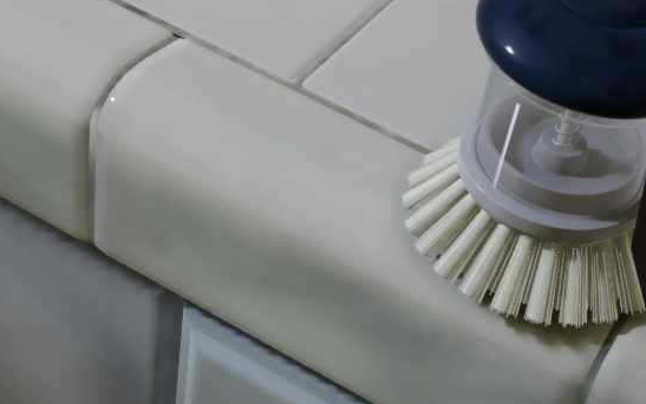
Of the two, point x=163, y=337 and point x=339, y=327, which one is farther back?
point x=163, y=337

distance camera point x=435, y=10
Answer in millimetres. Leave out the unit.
464

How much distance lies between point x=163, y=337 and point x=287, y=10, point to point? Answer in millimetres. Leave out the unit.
114

